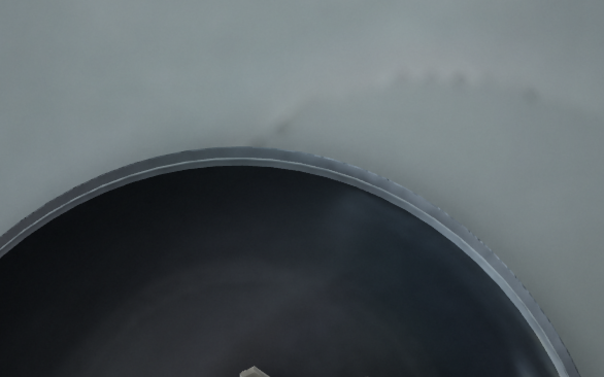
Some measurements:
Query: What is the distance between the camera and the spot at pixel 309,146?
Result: 15.4 cm
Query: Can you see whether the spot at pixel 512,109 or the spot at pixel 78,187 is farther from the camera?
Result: The spot at pixel 512,109
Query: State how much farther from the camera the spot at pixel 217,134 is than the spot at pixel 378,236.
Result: 2.6 cm
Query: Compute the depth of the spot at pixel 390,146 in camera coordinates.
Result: 15.4 cm
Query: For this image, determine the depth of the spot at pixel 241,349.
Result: 13.7 cm
